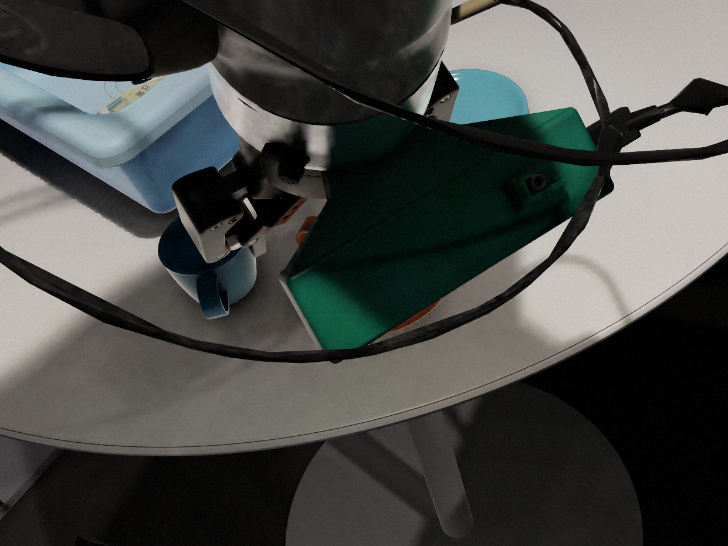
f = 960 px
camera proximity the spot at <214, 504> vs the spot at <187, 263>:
spot at <187, 263>
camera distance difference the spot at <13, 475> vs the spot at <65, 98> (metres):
1.1
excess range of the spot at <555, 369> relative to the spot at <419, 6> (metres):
1.5
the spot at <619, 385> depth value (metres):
1.7
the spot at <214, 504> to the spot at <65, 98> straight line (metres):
1.2
